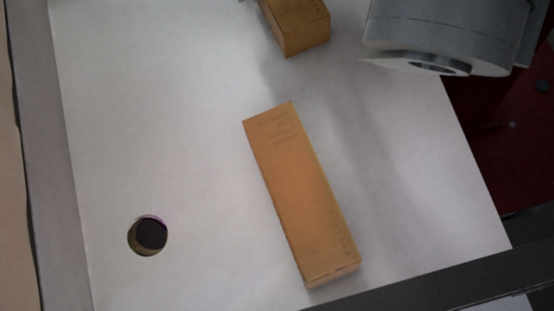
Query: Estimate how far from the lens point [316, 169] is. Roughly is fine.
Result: 26 inches
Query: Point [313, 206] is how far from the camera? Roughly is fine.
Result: 25 inches
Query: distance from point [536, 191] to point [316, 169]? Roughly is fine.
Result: 25 inches
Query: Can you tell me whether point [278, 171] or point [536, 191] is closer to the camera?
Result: point [278, 171]
